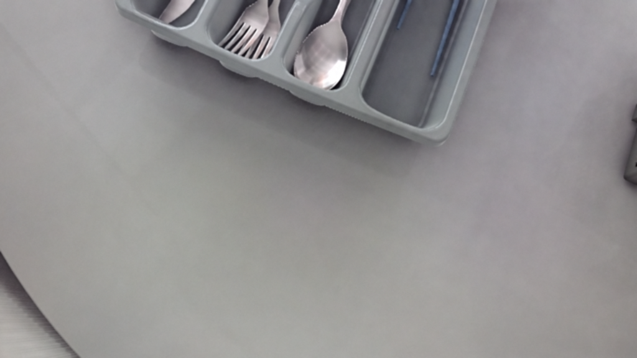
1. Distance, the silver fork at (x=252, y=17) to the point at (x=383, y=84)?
131 millimeters.
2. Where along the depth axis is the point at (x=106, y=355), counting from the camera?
413 millimeters.
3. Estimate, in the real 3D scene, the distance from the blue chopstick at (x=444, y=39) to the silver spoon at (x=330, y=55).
110 millimeters.
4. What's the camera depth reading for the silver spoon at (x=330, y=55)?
485 millimeters.
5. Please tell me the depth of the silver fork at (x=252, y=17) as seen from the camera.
485 millimeters.
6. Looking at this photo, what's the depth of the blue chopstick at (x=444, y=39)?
508 millimeters.
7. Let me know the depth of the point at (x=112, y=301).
423 millimeters.
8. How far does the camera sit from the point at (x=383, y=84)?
494 millimeters.
